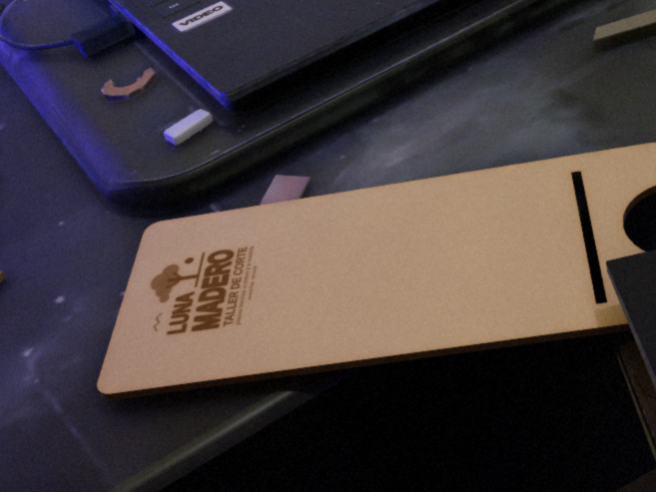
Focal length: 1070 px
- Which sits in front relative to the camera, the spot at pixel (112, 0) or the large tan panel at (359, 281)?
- The large tan panel at (359, 281).
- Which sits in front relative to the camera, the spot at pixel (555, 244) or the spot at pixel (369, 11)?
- The spot at pixel (555, 244).
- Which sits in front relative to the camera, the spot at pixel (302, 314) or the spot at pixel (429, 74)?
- The spot at pixel (302, 314).
